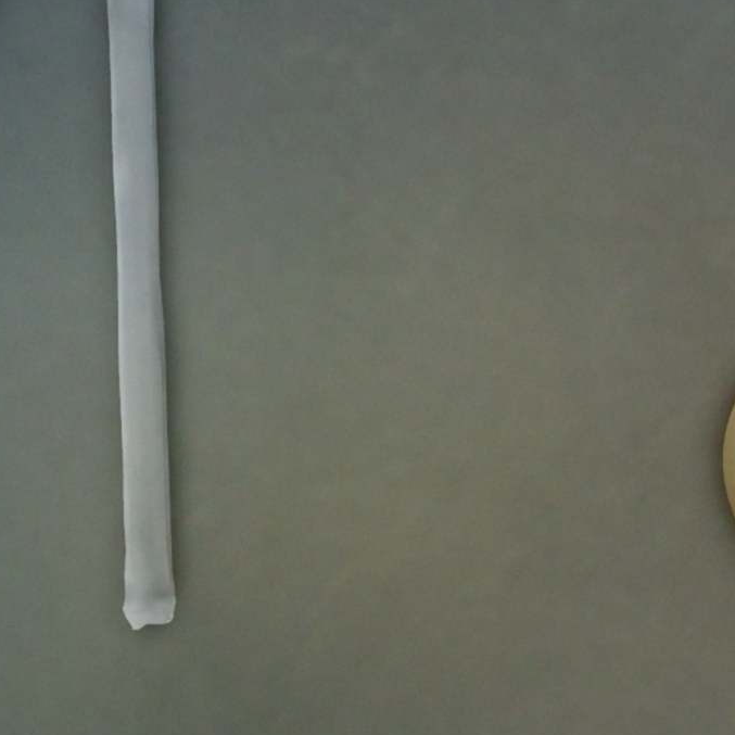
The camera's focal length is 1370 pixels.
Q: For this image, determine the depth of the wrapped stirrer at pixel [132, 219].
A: 28.6 centimeters
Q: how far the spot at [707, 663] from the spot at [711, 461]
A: 4.5 centimeters
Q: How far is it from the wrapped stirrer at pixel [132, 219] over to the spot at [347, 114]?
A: 5.2 centimeters
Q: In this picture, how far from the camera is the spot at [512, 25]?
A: 30.4 centimeters
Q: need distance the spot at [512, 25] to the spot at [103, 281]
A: 10.7 centimeters
